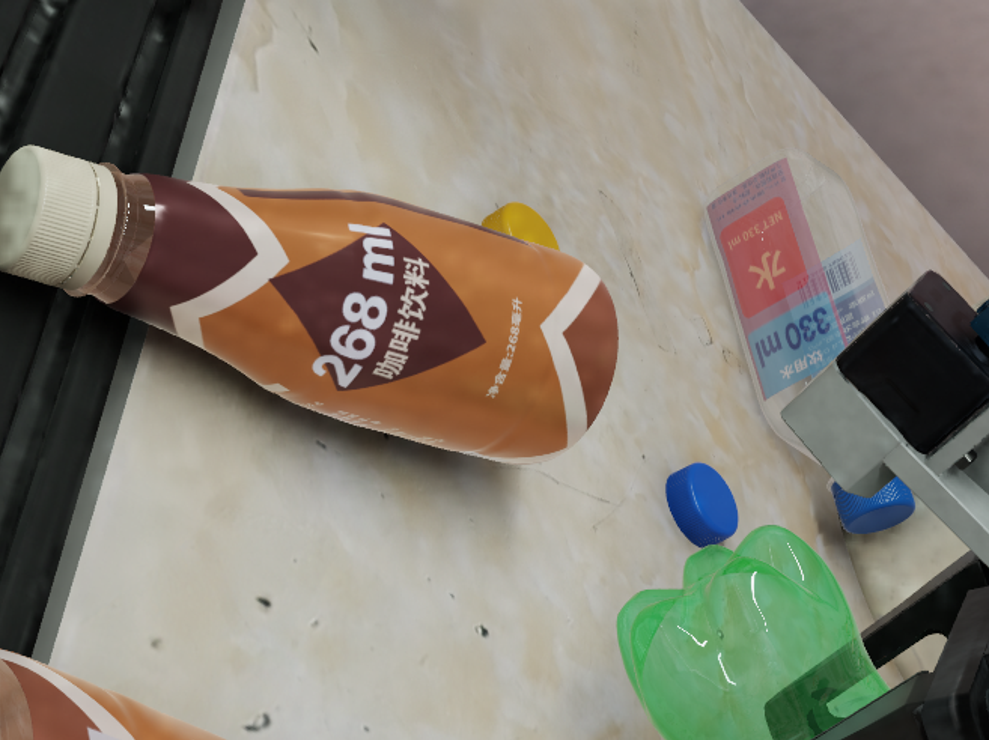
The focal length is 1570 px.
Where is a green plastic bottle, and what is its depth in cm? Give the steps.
Pixel: (765, 688)
Endpoints: (645, 713), (842, 589)
Size in pixels = √((842 - 645)² + (713 - 589)²) = 233 px
Actual size ≈ 6.0 cm
Depth = focal length · actual size / size in pixels = 1570 · 6.0 / 233 = 40.4 cm
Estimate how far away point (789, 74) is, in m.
0.859
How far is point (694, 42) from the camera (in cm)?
76.3
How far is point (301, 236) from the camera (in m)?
0.367
